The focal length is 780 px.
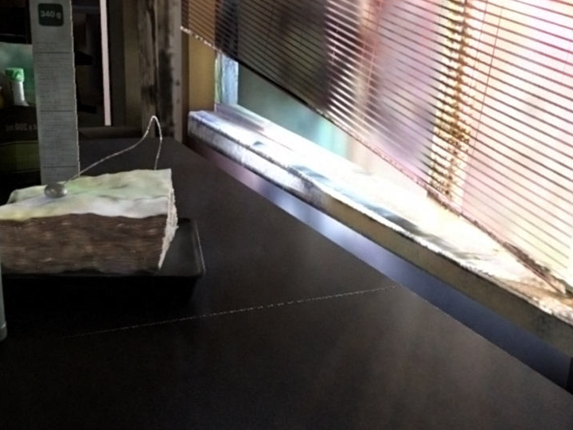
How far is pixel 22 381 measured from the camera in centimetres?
64.4

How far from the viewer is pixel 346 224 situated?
198.5cm

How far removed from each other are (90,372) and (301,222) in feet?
1.586

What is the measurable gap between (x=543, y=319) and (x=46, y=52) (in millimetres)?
940

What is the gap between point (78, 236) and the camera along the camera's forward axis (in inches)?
30.97

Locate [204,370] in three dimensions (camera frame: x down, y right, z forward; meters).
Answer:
(0.133, -0.069, 0.669)

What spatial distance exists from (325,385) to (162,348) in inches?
6.16

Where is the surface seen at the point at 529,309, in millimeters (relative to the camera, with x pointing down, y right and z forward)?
(173, 446, 1411)

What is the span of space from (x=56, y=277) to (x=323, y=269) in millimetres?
302

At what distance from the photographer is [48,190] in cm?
83.5

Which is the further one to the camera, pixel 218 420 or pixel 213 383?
pixel 213 383

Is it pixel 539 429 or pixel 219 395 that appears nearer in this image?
pixel 539 429

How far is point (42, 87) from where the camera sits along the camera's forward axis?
38.25 inches

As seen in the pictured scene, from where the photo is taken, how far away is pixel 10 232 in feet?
2.560

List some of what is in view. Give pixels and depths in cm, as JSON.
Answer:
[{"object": "box", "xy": [47, 3], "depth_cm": 94.7}]

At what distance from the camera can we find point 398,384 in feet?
2.147

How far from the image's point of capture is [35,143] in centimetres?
119.8
